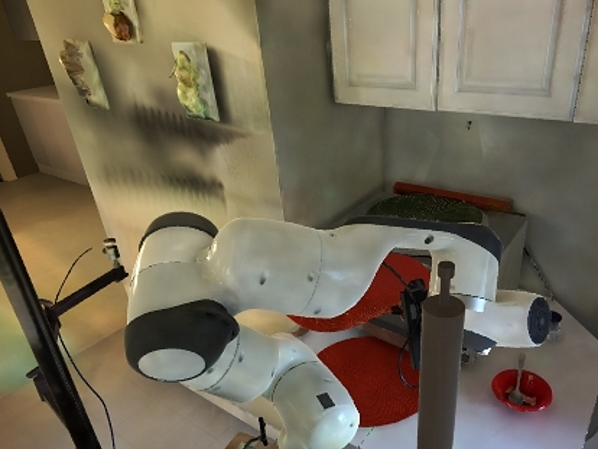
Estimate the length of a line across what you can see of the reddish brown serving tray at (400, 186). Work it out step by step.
Real size ≈ 43.2 cm
Opposite edges: (393, 186), (509, 207)
Size in the image = √((509 - 393)² + (207 - 186)²) = 118 px
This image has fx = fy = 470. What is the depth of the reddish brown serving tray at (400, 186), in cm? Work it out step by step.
Distance from the camera = focal length × real size / size in the image = 470 × 43.2 / 118 = 172.1 cm
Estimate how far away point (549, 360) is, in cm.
139.0
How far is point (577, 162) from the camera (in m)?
1.425
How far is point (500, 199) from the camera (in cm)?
161.9
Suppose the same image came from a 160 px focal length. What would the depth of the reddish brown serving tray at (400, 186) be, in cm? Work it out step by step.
Distance from the camera = focal length × real size / size in the image = 160 × 43.2 / 118 = 58.6 cm
